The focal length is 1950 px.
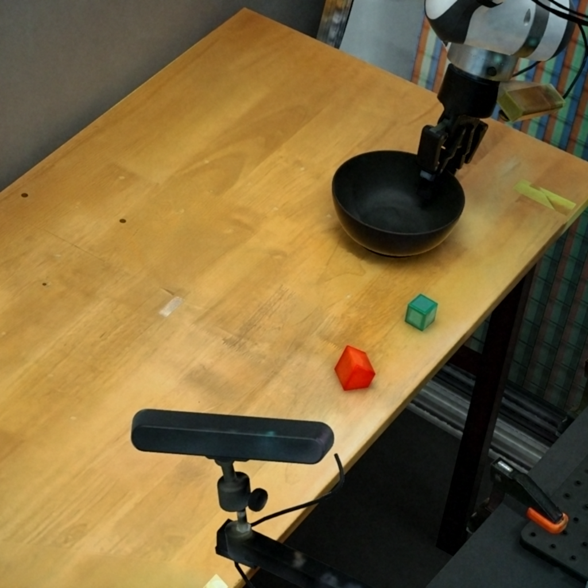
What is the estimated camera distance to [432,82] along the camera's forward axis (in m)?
3.05

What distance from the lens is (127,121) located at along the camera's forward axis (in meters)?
2.63

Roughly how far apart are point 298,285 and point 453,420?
3.023 ft

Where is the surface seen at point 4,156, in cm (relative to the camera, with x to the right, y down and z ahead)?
(-37.4, -17.8, 251.1)

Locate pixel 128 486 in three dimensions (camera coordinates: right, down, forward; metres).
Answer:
(-0.181, 0.211, 2.135)

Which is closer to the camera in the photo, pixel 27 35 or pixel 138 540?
pixel 138 540

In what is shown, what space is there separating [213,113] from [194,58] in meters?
0.13

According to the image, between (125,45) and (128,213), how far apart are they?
29.3 cm

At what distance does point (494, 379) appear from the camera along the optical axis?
9.290 ft

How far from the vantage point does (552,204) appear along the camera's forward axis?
8.511 ft

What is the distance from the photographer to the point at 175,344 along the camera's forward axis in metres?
2.31

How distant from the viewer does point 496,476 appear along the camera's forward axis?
7.098 feet

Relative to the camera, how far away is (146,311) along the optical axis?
2.35 m

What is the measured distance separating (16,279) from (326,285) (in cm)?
38.2

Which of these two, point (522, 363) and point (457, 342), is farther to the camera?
point (522, 363)

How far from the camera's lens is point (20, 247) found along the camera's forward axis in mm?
2413

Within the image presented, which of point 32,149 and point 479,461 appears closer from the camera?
point 32,149
